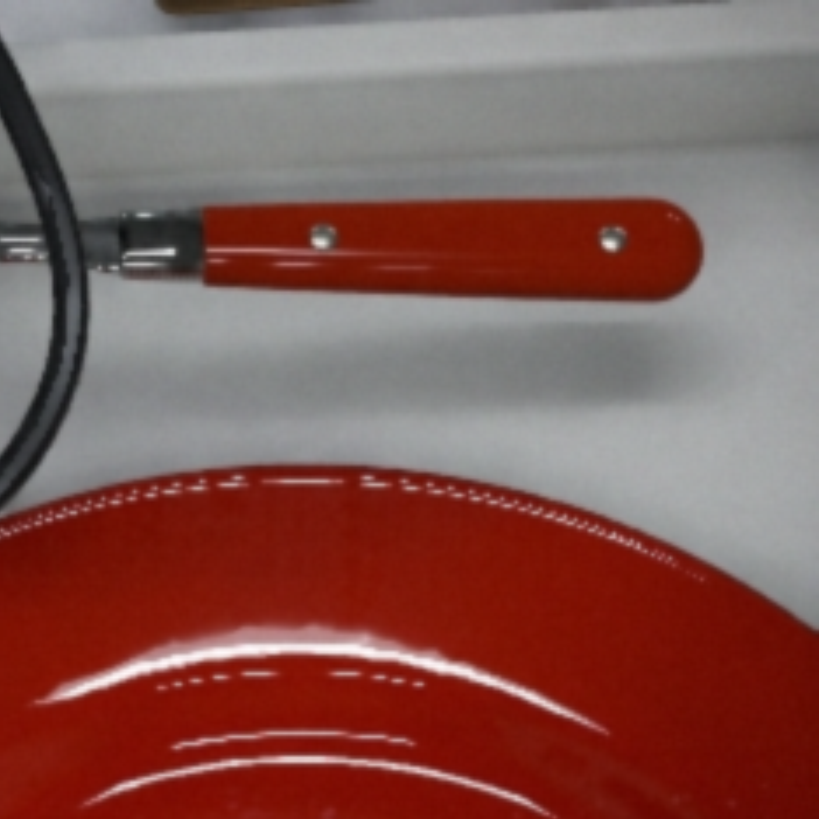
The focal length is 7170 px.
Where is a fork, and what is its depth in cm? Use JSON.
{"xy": [642, 250], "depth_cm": 123.4}
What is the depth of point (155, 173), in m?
1.306
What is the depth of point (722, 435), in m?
1.273
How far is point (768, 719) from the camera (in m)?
1.217
